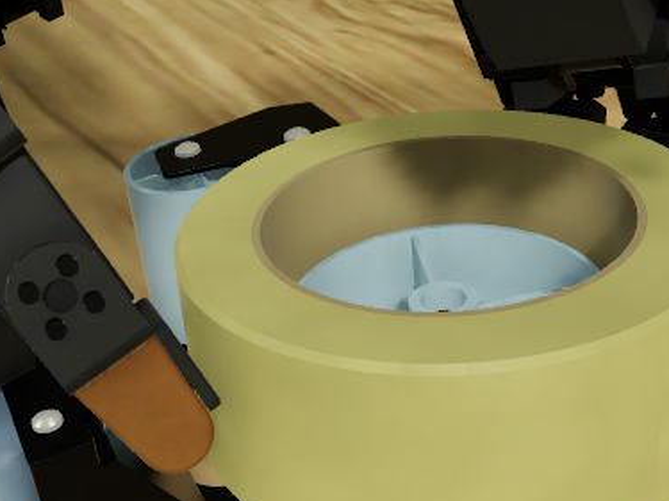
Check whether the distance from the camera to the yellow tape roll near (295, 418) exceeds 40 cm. Nope
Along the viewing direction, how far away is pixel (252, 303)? 23.8 cm
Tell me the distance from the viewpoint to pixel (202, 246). 26.0 cm
